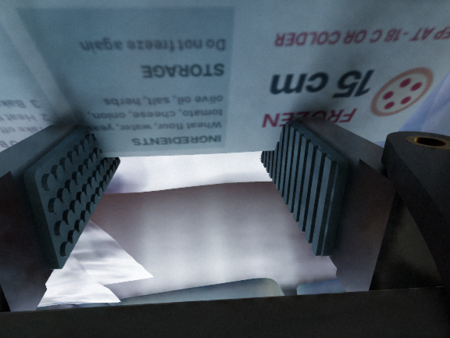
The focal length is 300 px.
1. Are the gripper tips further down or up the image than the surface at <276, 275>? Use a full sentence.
In the image, the gripper tips appear further up.
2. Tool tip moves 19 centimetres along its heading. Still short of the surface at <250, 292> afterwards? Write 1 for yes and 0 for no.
0
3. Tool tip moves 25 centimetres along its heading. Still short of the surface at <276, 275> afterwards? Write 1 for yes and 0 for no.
0
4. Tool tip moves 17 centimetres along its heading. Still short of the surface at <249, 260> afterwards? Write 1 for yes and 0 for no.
0
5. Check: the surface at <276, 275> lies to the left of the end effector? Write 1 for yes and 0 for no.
0
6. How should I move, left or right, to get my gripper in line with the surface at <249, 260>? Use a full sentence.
Horizontally, the surface at <249, 260> is offset from the gripper to the right.
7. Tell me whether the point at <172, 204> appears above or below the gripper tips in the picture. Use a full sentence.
In the picture, the point at <172, 204> is below the gripper tips.
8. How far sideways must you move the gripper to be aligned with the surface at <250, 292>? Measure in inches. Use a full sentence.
For the fingers to line up with the surface at <250, 292>, the hand should shift 2.1 inches to the right.
